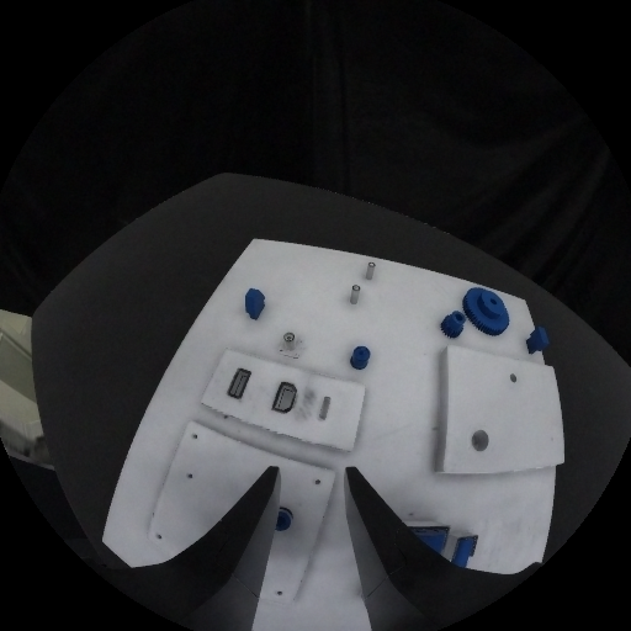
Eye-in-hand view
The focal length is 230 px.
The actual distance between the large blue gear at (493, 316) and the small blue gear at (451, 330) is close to 6.1 cm.
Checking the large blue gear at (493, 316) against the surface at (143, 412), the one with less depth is the surface at (143, 412).
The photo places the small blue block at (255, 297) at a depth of 19.2 cm.
